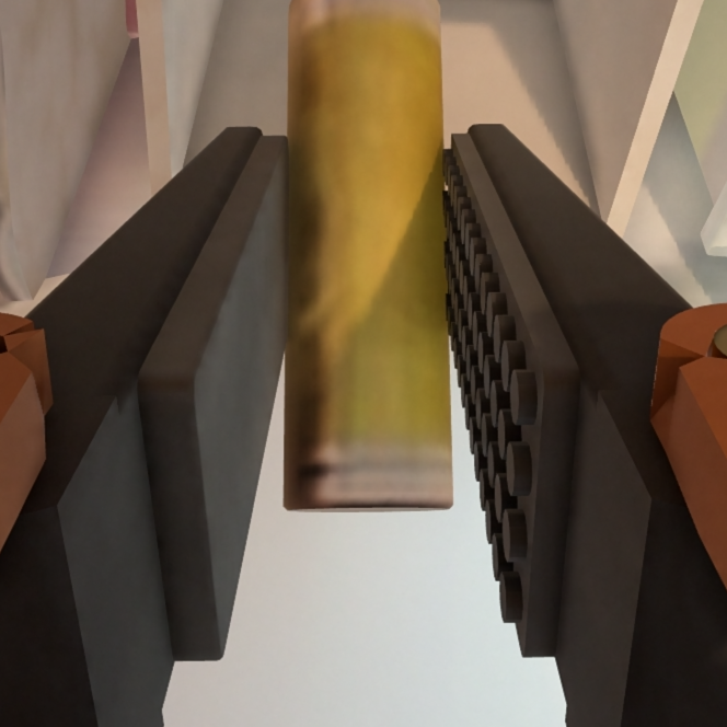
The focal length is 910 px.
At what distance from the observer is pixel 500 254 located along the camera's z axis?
2.59 inches

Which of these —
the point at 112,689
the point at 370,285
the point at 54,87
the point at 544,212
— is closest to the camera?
the point at 112,689

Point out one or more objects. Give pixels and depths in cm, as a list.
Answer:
- yellow cylinder [387, 276]: 9.7 cm

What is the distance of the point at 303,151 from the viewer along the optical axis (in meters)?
0.103

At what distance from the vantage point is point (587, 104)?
0.181 m

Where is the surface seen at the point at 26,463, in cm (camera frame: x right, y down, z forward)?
(-1.3, 0.4, 3.6)

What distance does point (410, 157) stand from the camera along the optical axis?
0.101m

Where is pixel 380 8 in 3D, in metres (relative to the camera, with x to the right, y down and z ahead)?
(0.002, -0.040, 0.103)

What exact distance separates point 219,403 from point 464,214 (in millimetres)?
33

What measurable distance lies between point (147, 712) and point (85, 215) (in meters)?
0.142

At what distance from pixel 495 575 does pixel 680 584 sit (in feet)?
0.084

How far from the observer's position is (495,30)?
0.208m

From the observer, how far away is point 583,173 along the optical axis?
0.176m

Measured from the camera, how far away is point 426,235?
0.101 m

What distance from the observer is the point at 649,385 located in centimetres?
4.5

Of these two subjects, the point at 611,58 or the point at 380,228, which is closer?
the point at 380,228

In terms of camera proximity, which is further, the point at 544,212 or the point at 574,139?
the point at 574,139
